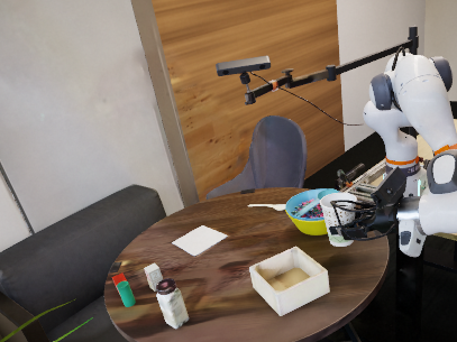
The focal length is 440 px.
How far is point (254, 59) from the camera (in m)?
1.395
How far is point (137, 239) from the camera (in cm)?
136.0
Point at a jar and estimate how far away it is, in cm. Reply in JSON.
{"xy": [172, 317], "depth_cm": 95.0}
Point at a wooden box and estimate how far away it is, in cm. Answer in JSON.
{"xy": [310, 279], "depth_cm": 94.5}
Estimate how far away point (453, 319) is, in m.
2.259
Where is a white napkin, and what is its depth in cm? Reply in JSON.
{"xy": [195, 245], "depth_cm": 126.2}
